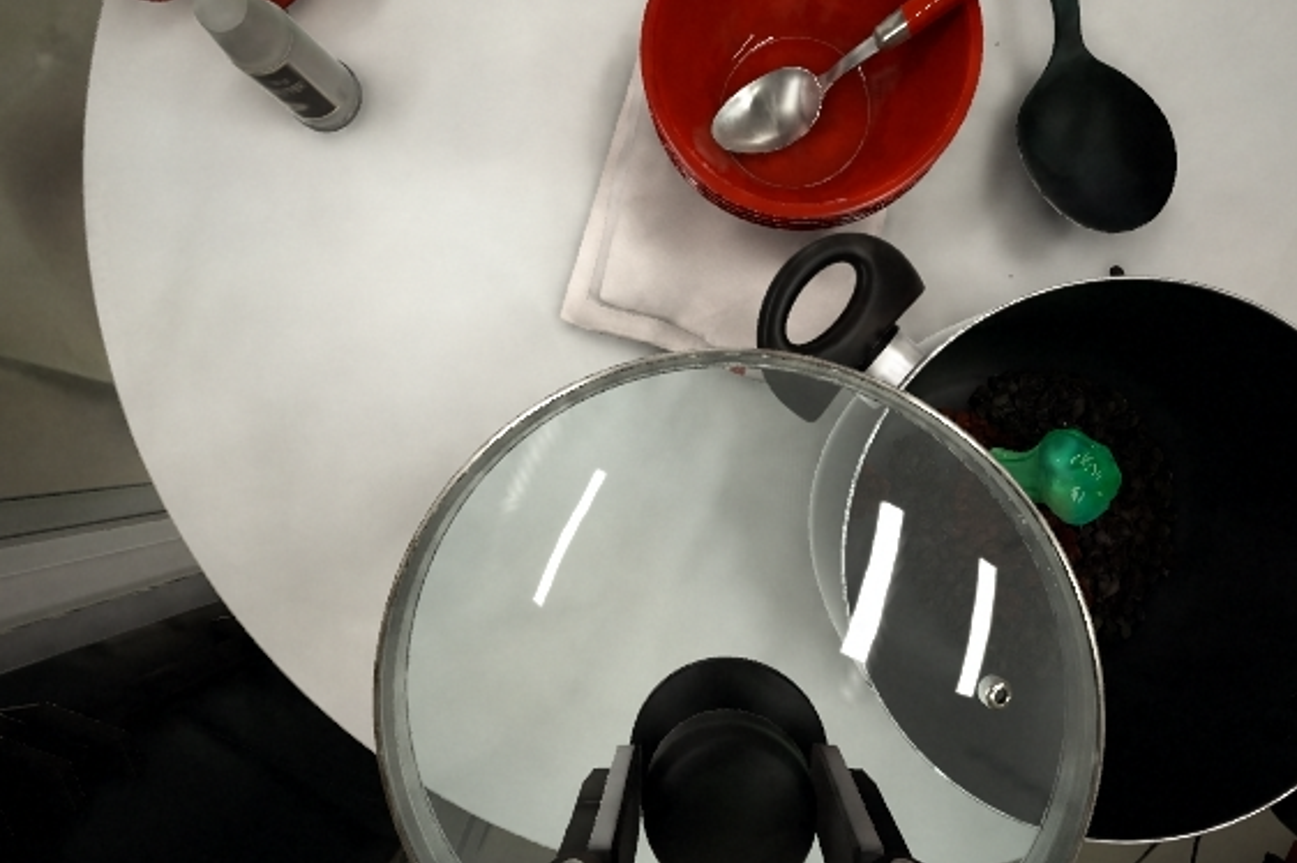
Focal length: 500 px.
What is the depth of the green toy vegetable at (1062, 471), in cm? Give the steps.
Real size ≈ 4.7 cm
Opposite edges: (1038, 447), (1102, 511)
Apparent size = √((1102 − 1038)² + (511 − 447)²) = 91 px
Depth = focal length × real size / apparent size = 500 × 4.7 / 91 = 25.8 cm
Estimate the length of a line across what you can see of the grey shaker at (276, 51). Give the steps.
Real size ≈ 3.9 cm
Opposite edges: (251, 80), (299, 26)
Apparent size = √((299 − 251)² + (80 − 26)²) = 72 px
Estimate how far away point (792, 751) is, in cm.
12.7
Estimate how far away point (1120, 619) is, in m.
0.303
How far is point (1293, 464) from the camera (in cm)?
24.9
